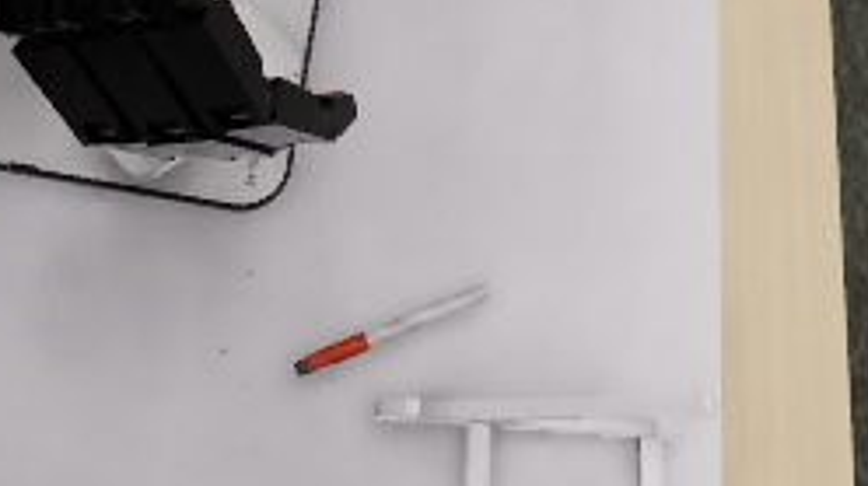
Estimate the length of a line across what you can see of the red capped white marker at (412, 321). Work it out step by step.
True size ~ 7.9 cm
Edge pixels: (367, 340), (487, 290)
Size in pixels = sqrt((487 - 367)**2 + (340 - 290)**2) = 130 px
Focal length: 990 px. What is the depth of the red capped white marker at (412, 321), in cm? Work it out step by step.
Distance from the camera = focal length * true size / size in pixels = 990 * 7.9 / 130 = 60.2 cm
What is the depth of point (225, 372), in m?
0.55
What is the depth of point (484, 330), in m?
0.59
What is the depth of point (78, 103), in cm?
42.8
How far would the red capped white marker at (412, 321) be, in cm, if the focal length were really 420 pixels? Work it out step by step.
Distance from the camera = focal length * true size / size in pixels = 420 * 7.9 / 130 = 25.5 cm
